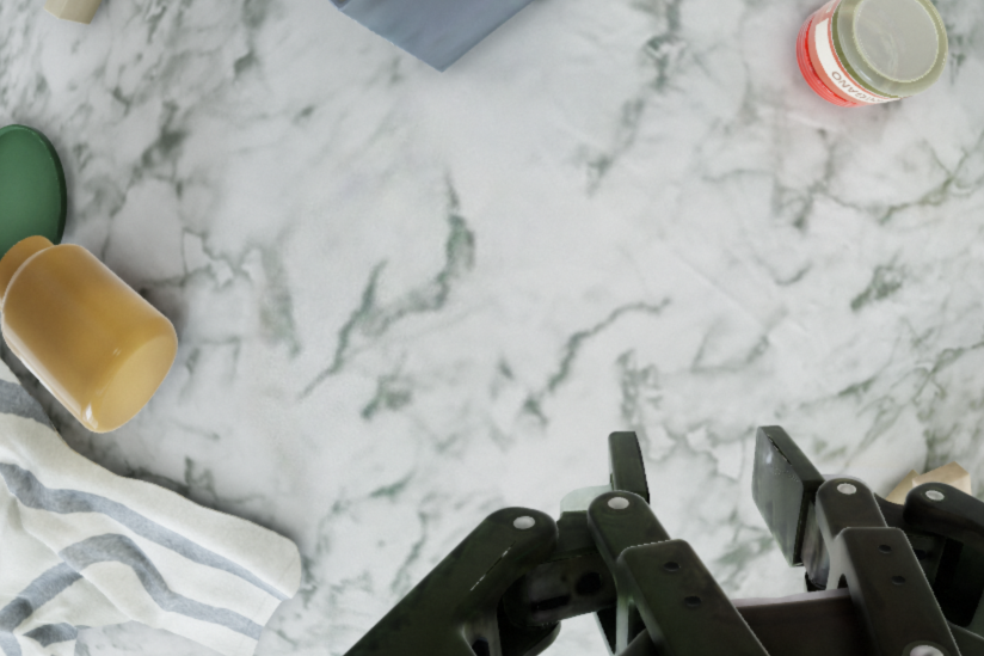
For the fingertips, which is closer: the surface at (223, 485) or the container @ (865, 31)?
=> The container @ (865, 31).
how far r the fingers from the surface at (171, 307)
[cm]
=> The gap is 24.9 cm.
